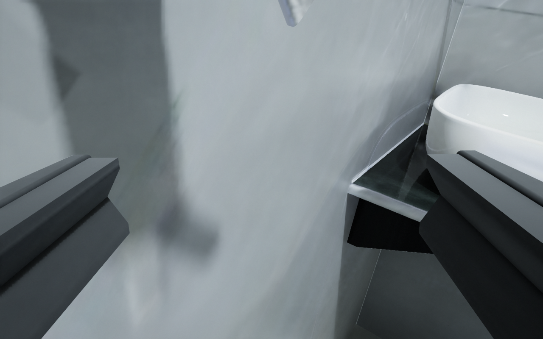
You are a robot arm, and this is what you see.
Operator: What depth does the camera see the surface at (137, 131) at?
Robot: 7.9 inches
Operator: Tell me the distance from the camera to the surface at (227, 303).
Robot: 14.5 inches
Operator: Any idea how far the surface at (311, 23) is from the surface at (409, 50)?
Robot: 14.3 inches
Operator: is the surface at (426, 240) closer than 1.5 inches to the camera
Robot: nope
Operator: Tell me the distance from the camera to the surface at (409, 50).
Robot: 24.2 inches
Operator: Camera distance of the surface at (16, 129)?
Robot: 5.9 inches
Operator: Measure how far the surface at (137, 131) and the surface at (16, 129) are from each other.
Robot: 2.3 inches
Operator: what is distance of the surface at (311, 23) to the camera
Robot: 12.4 inches
